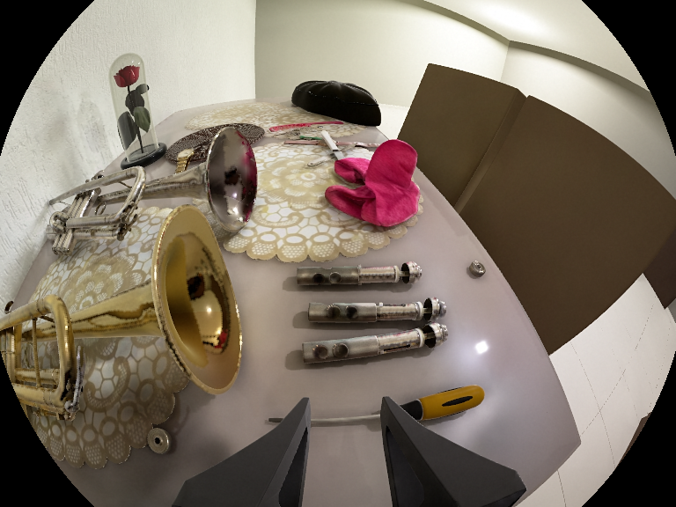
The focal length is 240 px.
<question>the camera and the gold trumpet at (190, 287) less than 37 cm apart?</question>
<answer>yes</answer>
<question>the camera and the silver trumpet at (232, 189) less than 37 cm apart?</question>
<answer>yes</answer>
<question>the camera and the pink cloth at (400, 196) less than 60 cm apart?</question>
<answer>yes</answer>
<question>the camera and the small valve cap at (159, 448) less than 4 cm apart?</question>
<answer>no</answer>
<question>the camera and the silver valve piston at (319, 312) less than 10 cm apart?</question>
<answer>no</answer>
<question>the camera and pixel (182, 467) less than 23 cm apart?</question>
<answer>yes</answer>
